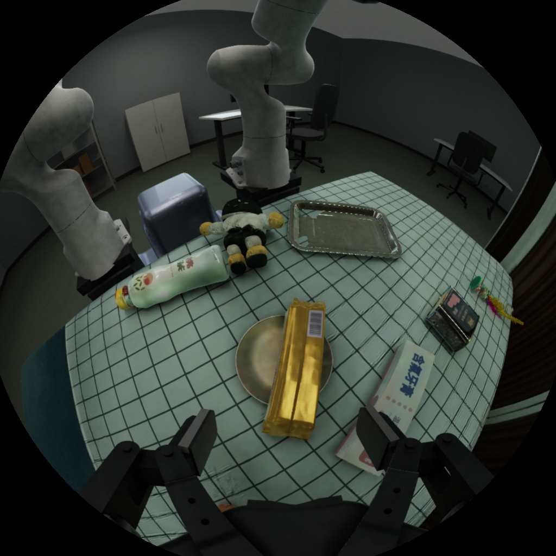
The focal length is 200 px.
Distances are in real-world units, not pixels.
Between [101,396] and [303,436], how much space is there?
325 millimetres

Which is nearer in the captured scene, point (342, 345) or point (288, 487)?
point (288, 487)

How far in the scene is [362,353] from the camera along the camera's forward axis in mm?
269

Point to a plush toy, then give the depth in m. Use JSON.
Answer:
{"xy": [245, 221], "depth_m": 0.348}

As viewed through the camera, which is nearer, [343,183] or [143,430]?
[143,430]

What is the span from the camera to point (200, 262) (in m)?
0.301

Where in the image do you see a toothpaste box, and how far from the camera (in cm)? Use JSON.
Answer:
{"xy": [410, 359], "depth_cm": 21.9}

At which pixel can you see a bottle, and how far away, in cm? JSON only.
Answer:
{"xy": [172, 282], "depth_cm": 29.1}

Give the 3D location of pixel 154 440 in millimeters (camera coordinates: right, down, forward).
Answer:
(-174, 228, 182)

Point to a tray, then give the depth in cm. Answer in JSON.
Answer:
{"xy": [370, 233], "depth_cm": 42.8}

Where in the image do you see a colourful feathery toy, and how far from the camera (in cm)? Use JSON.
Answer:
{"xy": [477, 281], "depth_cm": 31.1}

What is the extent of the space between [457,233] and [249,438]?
0.752m

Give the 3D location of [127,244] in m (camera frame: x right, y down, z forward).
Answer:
(-0.353, -0.080, 0.382)

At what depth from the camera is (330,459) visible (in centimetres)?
17.9

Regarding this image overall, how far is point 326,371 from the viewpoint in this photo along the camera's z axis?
24.8cm

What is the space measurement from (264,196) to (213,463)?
572 millimetres

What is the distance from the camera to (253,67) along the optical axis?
252 mm

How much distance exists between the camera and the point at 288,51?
215 mm

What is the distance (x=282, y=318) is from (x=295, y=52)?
511 mm

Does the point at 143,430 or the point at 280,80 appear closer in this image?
the point at 143,430

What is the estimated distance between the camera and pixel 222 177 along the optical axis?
22.95 inches

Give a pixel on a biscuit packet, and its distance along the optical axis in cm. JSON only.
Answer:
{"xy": [301, 340], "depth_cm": 22.7}

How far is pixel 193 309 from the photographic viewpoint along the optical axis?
31.3 cm
